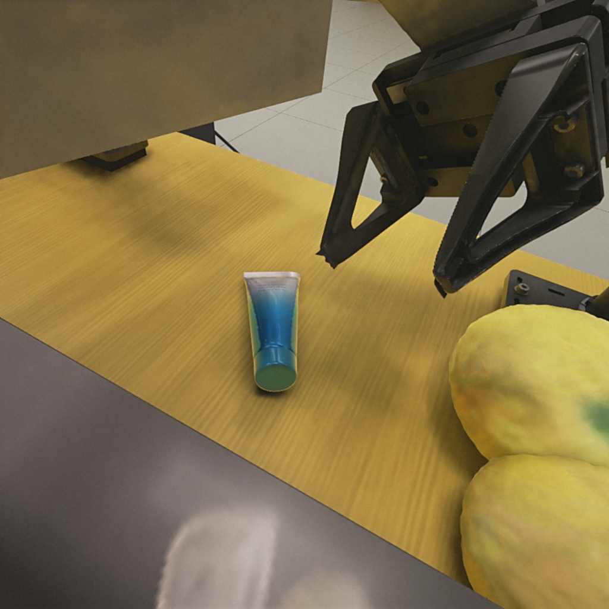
- Does the point at [493, 418] appear closer to the camera than the point at [58, 405] in this picture? Answer yes or no.
= no
- what depth is the point at [206, 457] at
Answer in mm.
= 107
- Are the camera and the point at [275, 200] less than 280 mm apart? Answer yes or no.
= no
- Camera-to-point at [420, 499] range? Answer in mm.
= 228
- If you measured straight from the point at [206, 457] to the point at [493, 418] with a ruler, what would you get? Answer in mm.
= 174
- Report the point-to-point distance between the point at [58, 405] and the point at [33, 15]. Answer in mm.
= 187
- 360 mm — is the point at [33, 15] closer than that to the camera? Answer yes or no.
= yes
- How far off is the point at [4, 41] from whoever took this picture? Answer in mm.
= 165
